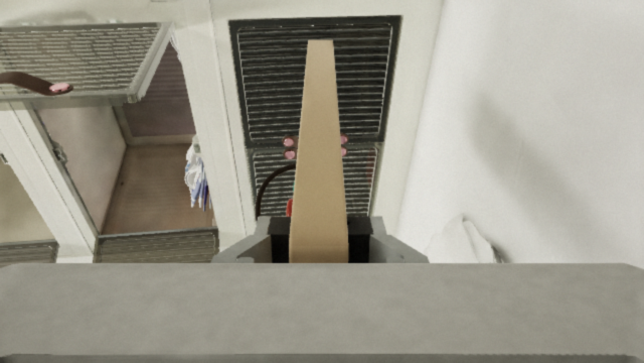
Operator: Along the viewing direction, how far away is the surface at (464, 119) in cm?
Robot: around 49.9 cm
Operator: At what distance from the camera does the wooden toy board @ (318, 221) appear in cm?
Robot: around 16.4 cm
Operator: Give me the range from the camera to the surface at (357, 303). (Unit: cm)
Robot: around 11.9 cm
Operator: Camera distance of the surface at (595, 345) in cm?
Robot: around 10.6 cm
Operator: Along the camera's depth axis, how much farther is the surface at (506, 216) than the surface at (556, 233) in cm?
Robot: around 7.6 cm
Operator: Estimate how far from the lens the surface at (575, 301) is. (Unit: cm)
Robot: around 11.9 cm
